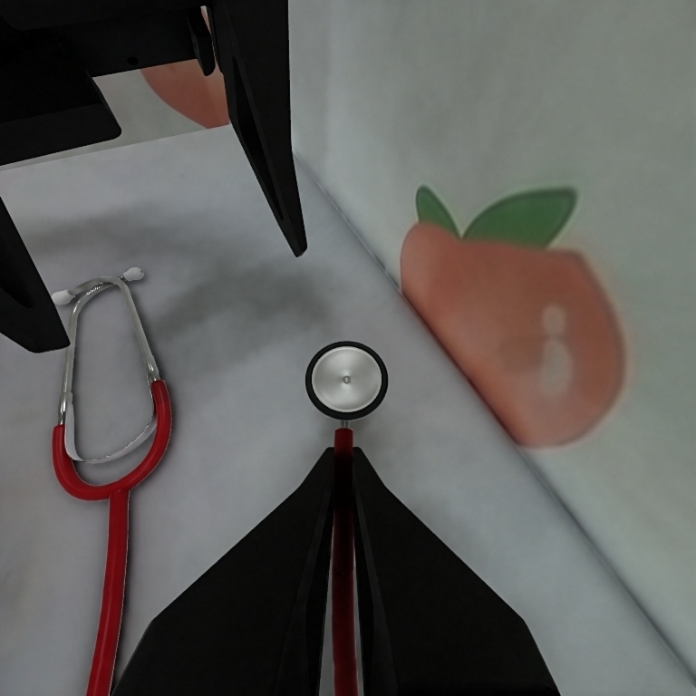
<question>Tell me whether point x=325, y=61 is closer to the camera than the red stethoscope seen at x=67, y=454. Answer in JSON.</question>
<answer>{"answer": false}</answer>
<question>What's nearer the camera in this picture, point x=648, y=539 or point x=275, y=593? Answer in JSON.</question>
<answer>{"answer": "point x=275, y=593"}</answer>
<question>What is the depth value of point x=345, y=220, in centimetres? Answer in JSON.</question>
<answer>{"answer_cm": 29.9}</answer>
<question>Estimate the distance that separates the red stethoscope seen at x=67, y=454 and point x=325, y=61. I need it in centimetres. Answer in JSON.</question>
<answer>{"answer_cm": 33.3}</answer>
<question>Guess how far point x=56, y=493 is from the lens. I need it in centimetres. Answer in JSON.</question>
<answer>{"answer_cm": 16.3}</answer>
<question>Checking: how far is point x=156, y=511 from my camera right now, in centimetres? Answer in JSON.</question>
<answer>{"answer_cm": 15.7}</answer>
